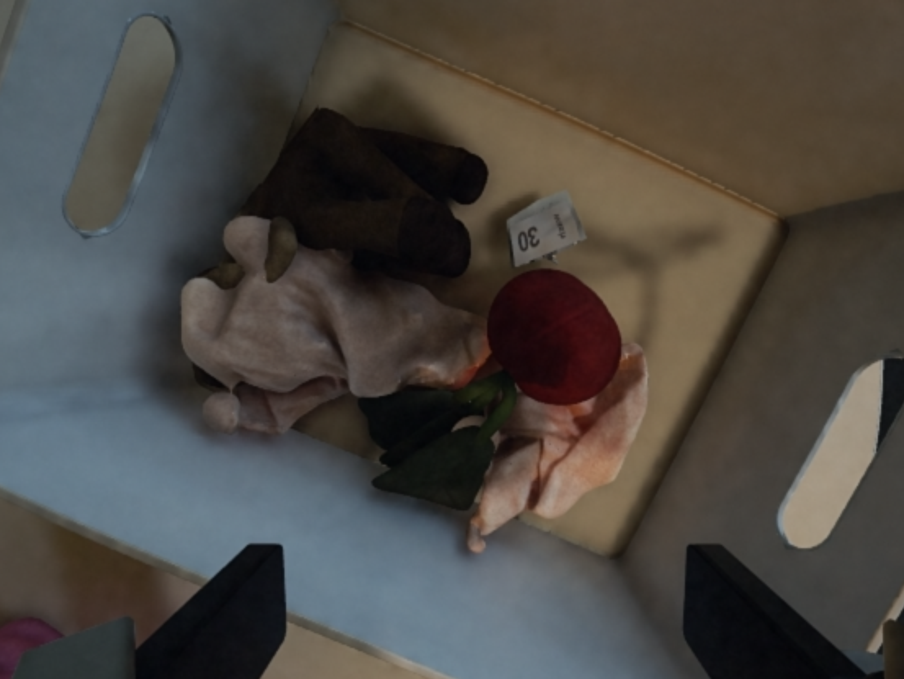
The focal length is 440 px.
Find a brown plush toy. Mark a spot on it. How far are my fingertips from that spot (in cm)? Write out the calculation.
Where the fingertips would meet: at (483, 557), depth ≈ 10.8 cm
Brown plush toy: at (303, 208), depth ≈ 23.8 cm
Ahead = object depth - fingertip depth = 23.8 - 10.8 = 13.0 cm
Right of the fingertips ≈ -9.6 cm
Down from the fingertips ≈ -13.2 cm
Straight-line distance = √(ahead² + right² + down²) = √(13.0² + (-9.6)² + (-13.2)²) = 20.9 cm
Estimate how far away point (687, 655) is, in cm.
23.8
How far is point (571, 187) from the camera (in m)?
0.301
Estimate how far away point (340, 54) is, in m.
0.295
